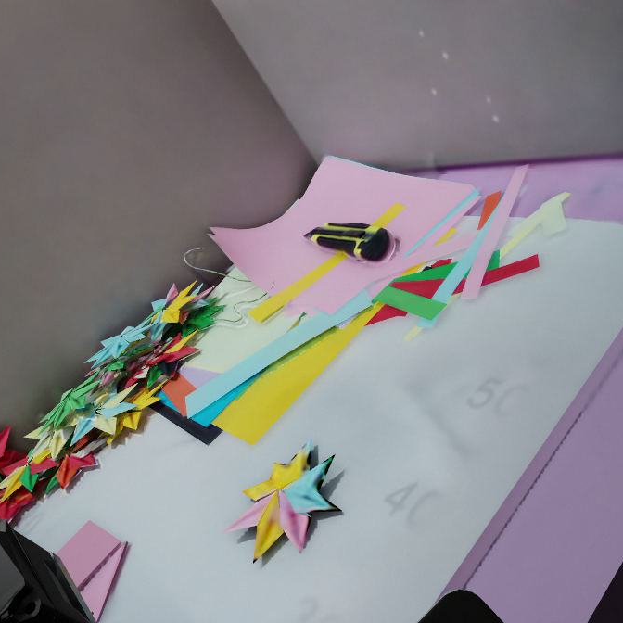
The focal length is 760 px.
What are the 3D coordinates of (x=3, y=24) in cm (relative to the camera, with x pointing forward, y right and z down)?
(82.8, -33.3, -31.0)

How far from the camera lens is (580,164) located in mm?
742

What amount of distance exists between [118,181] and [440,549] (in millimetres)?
622

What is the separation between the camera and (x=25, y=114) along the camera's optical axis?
850 mm

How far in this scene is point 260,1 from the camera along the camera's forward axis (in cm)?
89.5

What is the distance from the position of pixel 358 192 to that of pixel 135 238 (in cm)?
27.8

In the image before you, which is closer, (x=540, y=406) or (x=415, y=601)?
(x=415, y=601)

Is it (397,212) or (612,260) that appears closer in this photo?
(612,260)

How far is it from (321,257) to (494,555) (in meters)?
0.474

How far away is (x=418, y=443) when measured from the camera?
55.4 cm

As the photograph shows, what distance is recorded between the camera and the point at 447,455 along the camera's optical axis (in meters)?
0.529

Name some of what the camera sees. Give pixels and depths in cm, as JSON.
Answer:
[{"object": "pink strip", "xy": [481, 256], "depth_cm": 68.6}, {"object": "yellow paper sheet", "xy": [268, 396], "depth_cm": 70.4}, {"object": "light blue paper strip", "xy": [297, 336], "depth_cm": 74.4}, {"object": "large pink paper sheets", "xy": [267, 256], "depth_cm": 92.8}]

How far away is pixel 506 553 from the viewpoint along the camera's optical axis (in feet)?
1.458

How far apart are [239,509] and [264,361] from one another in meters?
0.174

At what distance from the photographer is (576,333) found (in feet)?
1.815

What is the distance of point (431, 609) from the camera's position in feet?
0.551

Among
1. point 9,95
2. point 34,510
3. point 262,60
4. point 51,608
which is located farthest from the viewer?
point 262,60

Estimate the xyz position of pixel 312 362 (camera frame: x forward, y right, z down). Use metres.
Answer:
(0.709, 0.001, 0.047)
